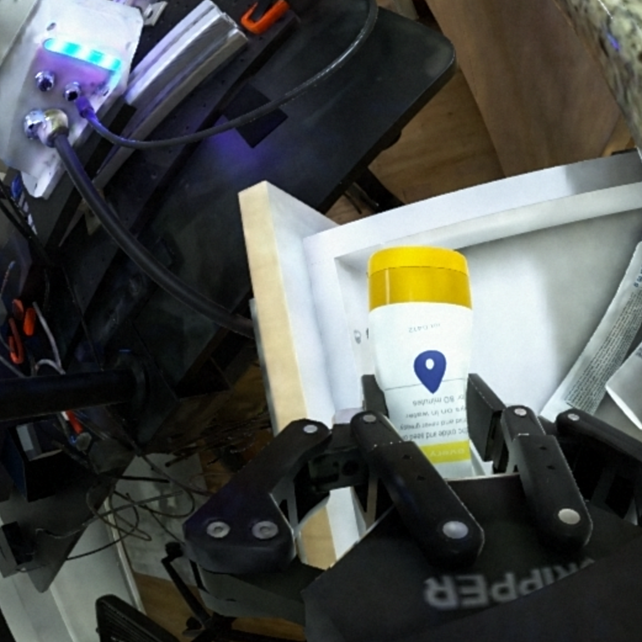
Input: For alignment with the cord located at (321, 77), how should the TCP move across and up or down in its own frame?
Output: 1.8in left / 6.7in up
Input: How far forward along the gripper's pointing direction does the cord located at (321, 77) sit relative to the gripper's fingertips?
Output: roughly 4.4in
